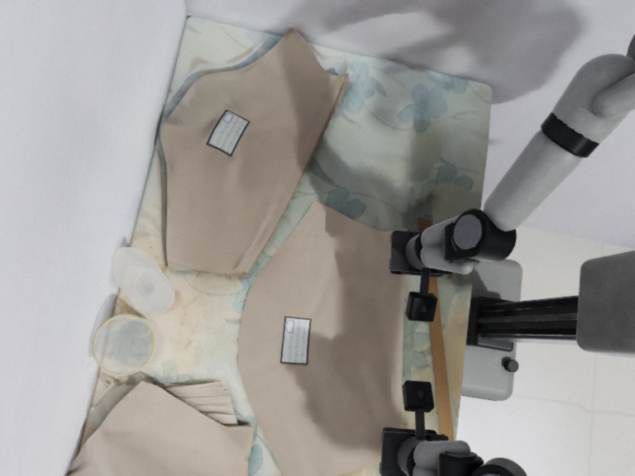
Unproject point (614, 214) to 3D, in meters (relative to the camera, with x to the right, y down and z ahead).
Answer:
(0.975, -0.077, 1.675)

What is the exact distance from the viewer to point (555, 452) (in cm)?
184.0

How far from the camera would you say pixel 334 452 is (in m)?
0.869

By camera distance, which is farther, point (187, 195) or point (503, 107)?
point (503, 107)

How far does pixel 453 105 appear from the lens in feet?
3.339

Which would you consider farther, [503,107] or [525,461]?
[525,461]

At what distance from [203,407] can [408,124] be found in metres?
0.640

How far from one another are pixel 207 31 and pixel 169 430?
2.365 feet

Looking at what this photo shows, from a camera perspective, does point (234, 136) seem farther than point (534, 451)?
No

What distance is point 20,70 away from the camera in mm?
419

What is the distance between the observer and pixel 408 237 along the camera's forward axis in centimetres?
82.4

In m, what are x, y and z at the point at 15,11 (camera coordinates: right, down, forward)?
(-0.234, -0.175, 0.395)

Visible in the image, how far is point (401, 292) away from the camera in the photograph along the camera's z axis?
3.070ft

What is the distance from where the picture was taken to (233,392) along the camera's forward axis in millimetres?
867

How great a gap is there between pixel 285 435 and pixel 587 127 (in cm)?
65.1

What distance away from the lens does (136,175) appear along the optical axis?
33.20 inches

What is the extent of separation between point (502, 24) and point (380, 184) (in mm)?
339

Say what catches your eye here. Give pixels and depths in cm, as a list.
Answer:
- flat brown sheet (332, 373): 89.2 cm
- clear drinking glass (142, 338): 80.9 cm
